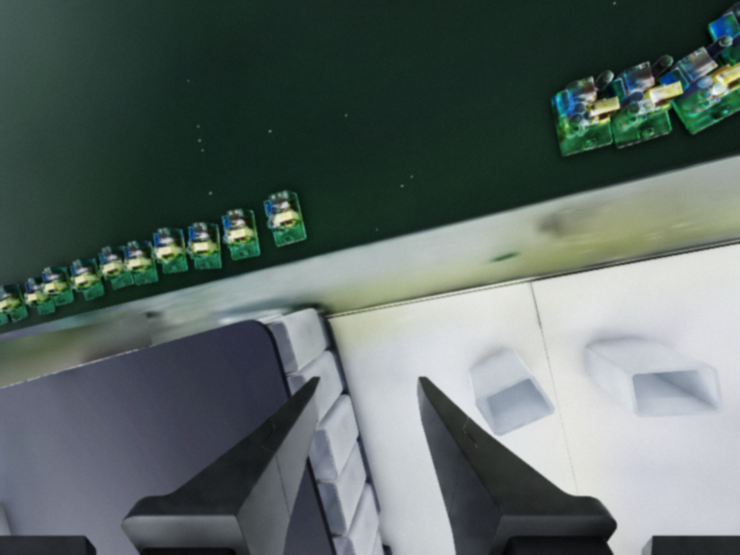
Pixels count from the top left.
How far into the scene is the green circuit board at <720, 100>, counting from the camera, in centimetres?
17.5 centimetres
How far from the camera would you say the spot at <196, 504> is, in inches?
2.7 inches
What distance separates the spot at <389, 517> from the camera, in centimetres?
23.6 centimetres
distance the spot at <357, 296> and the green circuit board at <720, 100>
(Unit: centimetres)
26.2 centimetres
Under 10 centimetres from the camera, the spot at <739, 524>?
no
